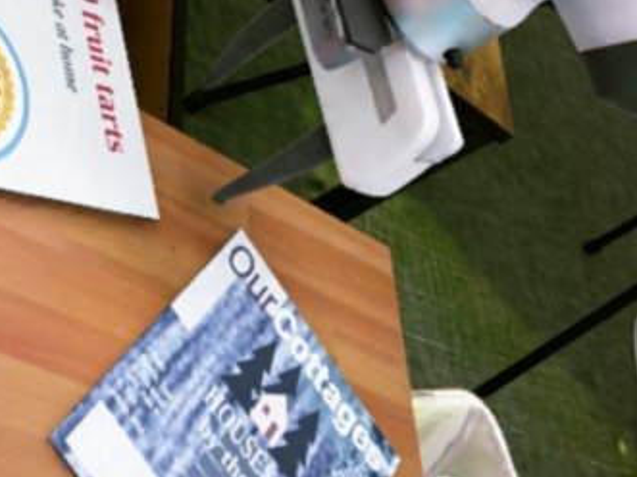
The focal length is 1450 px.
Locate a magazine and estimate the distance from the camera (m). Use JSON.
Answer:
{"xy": [24, 62], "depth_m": 0.936}

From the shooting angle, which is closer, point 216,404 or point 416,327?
point 216,404

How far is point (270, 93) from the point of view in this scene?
6.864 feet

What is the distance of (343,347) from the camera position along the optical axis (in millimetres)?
1109

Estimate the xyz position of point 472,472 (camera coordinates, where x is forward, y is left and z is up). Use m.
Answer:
(1.402, -0.147, -0.223)

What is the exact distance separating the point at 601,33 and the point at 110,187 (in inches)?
12.93

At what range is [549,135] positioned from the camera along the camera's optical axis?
282.3 centimetres

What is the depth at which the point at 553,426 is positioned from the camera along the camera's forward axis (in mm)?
2331

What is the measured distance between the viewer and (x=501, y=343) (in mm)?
2313

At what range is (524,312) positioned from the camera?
7.943ft

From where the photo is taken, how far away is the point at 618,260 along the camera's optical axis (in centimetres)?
282.3

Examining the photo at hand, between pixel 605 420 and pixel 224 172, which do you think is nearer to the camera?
pixel 224 172

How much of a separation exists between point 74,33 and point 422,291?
4.139 feet

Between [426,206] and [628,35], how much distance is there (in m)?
1.428

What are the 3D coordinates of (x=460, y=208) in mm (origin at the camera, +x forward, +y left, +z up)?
(2403, -234, 49)

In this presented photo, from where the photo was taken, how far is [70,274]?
90.5cm

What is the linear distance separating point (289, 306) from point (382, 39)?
0.854 ft

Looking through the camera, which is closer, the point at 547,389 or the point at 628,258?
the point at 547,389
